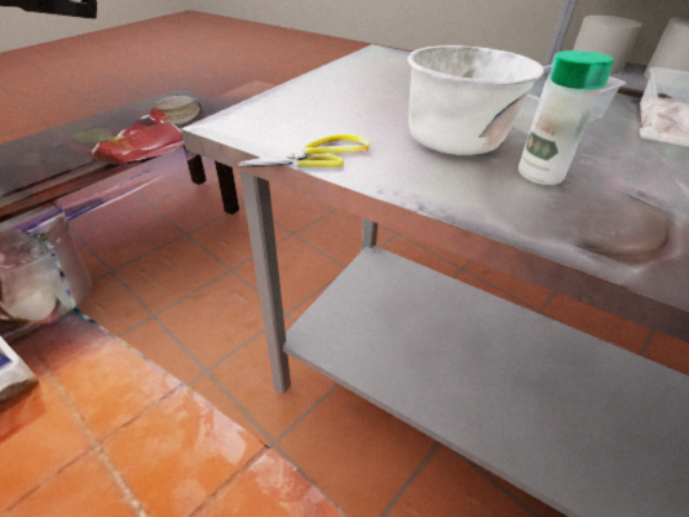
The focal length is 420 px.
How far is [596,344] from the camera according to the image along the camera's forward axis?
1.055m

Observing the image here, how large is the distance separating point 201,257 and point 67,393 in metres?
0.604

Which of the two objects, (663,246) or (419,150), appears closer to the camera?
(663,246)

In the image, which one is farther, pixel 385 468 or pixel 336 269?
pixel 336 269

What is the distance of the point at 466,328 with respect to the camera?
1.082 metres

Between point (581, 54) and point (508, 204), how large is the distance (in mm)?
184

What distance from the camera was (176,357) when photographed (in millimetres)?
1230

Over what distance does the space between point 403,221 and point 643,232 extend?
0.890 ft

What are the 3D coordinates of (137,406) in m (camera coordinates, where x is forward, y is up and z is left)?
(1.111, -0.394, 0.550)

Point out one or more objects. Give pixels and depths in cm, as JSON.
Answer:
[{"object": "yellow handled scissors", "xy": [327, 160], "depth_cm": 56.2}, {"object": "green capped shaker", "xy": [559, 140], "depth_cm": 50.7}, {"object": "white round container", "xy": [473, 87], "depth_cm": 52.1}, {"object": "clear box", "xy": [657, 114], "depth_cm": 63.2}]

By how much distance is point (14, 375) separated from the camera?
1046mm

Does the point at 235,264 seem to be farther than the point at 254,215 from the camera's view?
Yes

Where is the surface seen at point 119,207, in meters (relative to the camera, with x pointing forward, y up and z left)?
(1.790, 0.219, 0.964)

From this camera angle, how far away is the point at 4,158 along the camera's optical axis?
123.9 cm

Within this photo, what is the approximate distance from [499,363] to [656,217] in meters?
0.588

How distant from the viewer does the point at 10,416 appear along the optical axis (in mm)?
1081

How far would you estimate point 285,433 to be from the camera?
1.066 m

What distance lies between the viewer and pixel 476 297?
3.825ft
